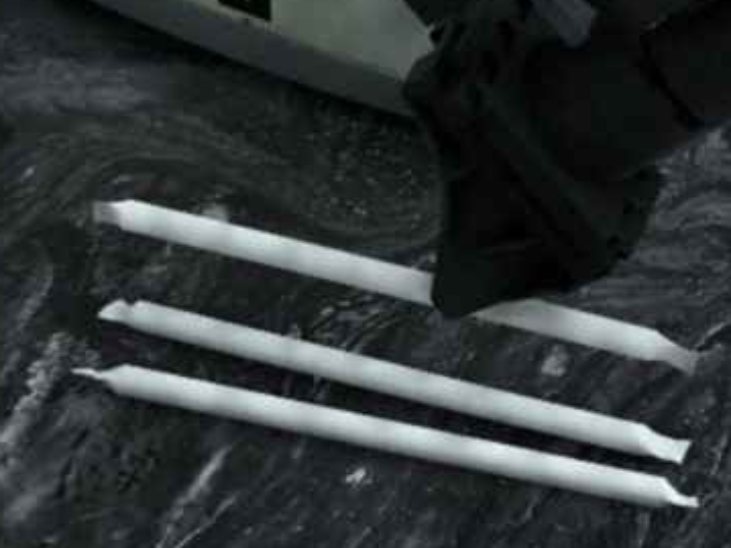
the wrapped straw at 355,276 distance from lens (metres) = 1.6
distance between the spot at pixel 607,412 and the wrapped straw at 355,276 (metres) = 0.1
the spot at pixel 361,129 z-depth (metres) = 1.7
